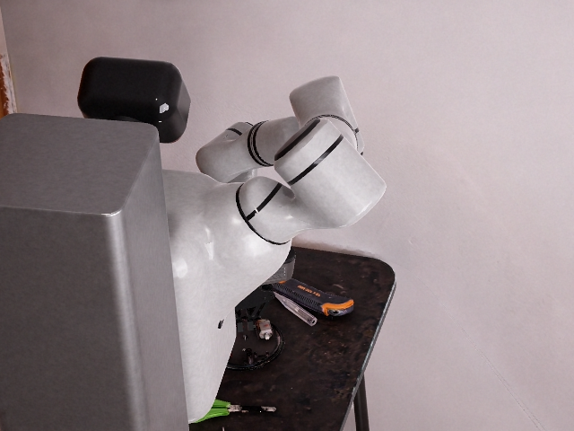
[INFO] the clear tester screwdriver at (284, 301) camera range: 9 ft
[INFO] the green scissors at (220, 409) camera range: 8 ft
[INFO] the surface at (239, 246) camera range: 6 ft
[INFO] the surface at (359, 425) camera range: 9 ft
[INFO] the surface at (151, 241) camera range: 6 ft
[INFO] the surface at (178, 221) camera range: 6 ft
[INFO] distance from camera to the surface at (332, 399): 8 ft
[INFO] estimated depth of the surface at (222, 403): 8 ft
